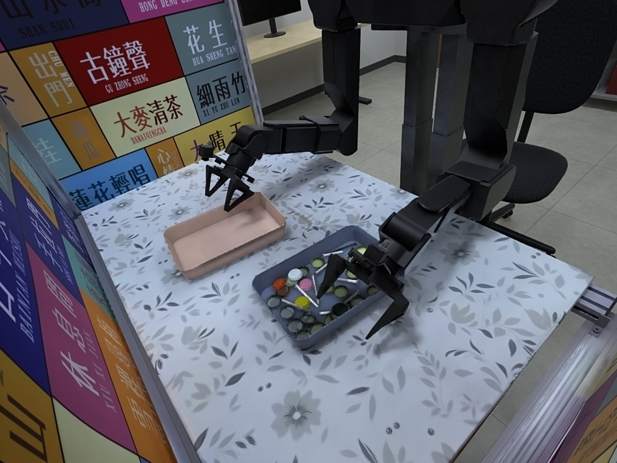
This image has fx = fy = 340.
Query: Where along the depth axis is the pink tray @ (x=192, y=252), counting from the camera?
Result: about 821 millimeters
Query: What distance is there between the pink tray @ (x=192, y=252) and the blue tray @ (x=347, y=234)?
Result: about 374 millimeters
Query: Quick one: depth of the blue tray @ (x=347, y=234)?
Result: about 767 millimeters
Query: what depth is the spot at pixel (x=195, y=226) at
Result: about 877 millimeters
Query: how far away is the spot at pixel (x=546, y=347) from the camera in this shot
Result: about 1283 millimeters
